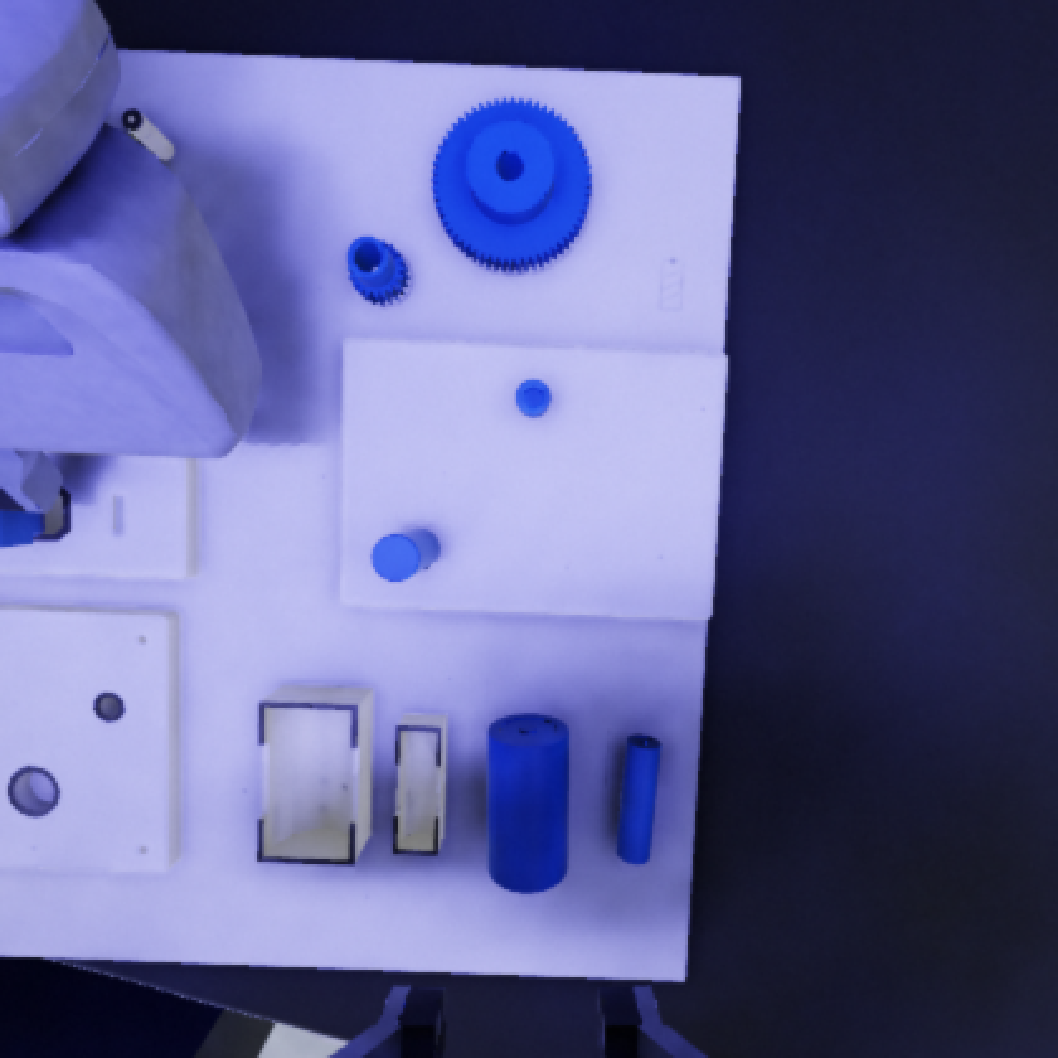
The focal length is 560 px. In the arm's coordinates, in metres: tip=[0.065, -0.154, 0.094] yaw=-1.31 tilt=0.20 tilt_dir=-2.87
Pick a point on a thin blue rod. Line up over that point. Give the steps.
Thin blue rod: pixel (631, 809)
Where the gripper would land: (527, 873)
Error right in the image ≈ 0.043 m
Error up in the image ≈ 0.013 m
Image right, in the arm's axes = (cos(yaw), sin(yaw)) = (cos(-1.31), sin(-1.31)) = (0.258, -0.966)
Image up, in the arm's axes = (-sin(yaw), cos(yaw)) = (0.966, 0.258)
Move = error right × image right + error up × image up = 0.043 × (0.258, -0.966) + 0.013 × (0.966, 0.258) = (0.024, -0.038) m
New position = tip + move = (0.065, -0.154) + (0.024, -0.038) = (0.089, -0.192) m
Length of the move = √(0.024² + (-0.038)²) = 0.045 m
Lined up before moving (within 0.02 m)? 0.045 ≥ 0.02, so no
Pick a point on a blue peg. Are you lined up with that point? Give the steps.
Blue peg: pixel (409, 545)
Where the gripper would land: (527, 873)
Error right in the image ≈ -0.038 m
Error up in the image ≈ 0.126 m
Image right, in the arm's axes = (cos(yaw), sin(yaw)) = (cos(-1.31), sin(-1.31)) = (0.258, -0.966)
Image up, in the arm's axes = (-sin(yaw), cos(yaw)) = (0.966, 0.258)
Move = error right × image right + error up × image up = -0.038 × (0.258, -0.966) + 0.126 × (0.966, 0.258) = (0.112, 0.069) m
New position = tip + move = (0.065, -0.154) + (0.112, 0.069) = (0.177, -0.085) m
Length of the move = √(0.112² + 0.069²) = 0.132 m
Lined up (within 0.02 m)? 0.132 ≥ 0.02, so no
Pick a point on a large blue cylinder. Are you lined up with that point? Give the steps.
Large blue cylinder: pixel (515, 802)
Where the gripper would land: (527, 873)
Error right in the image ≈ -0.004 m
Error up in the image ≈ 0.028 m
Image right, in the arm's axes = (cos(yaw), sin(yaw)) = (cos(-1.31), sin(-1.31)) = (0.258, -0.966)
Image up, in the arm's axes = (-sin(yaw), cos(yaw)) = (0.966, 0.258)
Move = error right × image right + error up × image up = -0.004 × (0.258, -0.966) + 0.028 × (0.966, 0.258) = (0.026, 0.011) m
New position = tip + move = (0.065, -0.154) + (0.026, 0.011) = (0.091, -0.143) m
Length of the move = √(0.026² + 0.011²) = 0.028 m
Lined up (within 0.02 m)? 0.028 ≥ 0.02, so no
